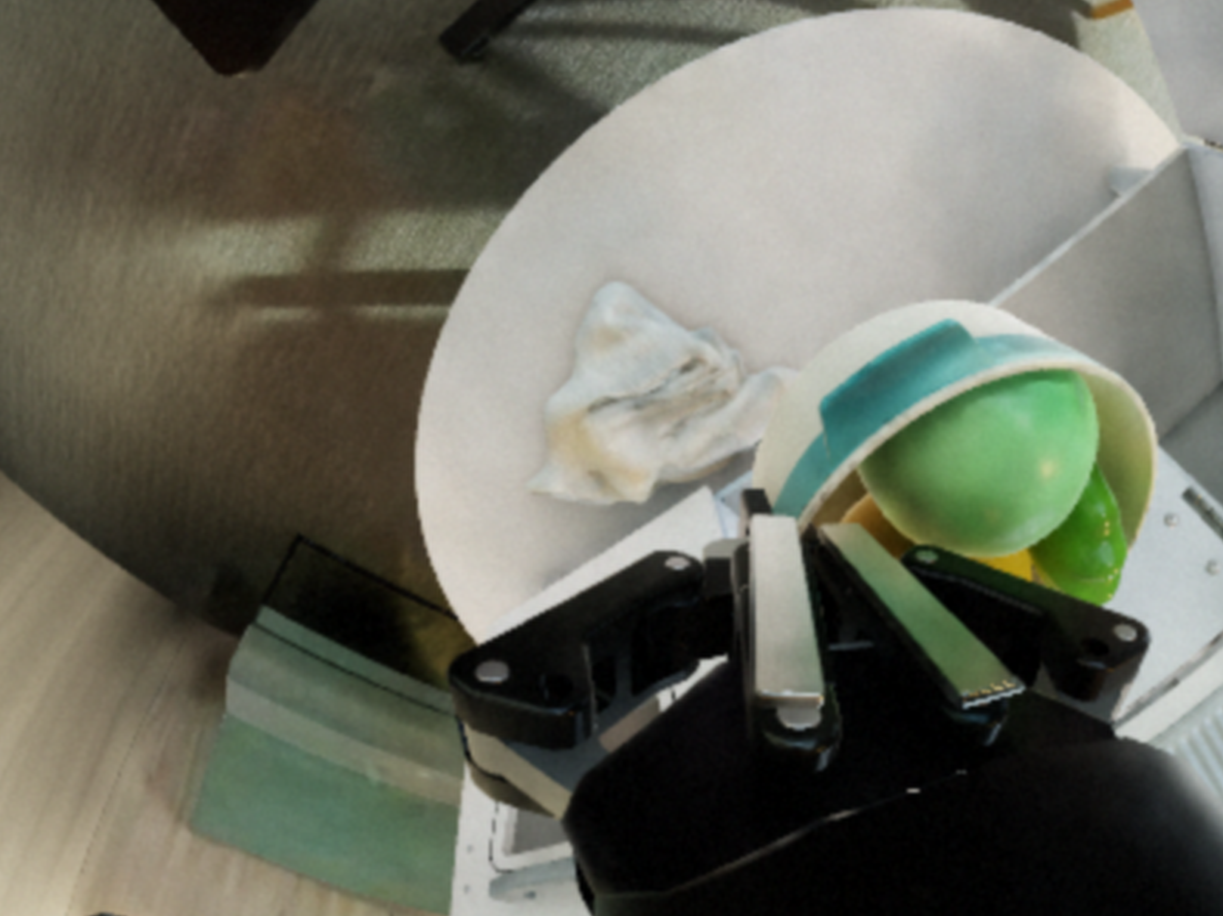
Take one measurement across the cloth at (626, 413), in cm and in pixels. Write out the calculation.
True span ≈ 15.5 cm
Endpoints: (566, 383), (727, 464)
Span in pixels = sqrt((727 - 566)^2 + (464 - 383)^2) = 180 px
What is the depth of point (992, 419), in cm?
11.9
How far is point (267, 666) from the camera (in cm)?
111.1
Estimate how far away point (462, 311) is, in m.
0.439
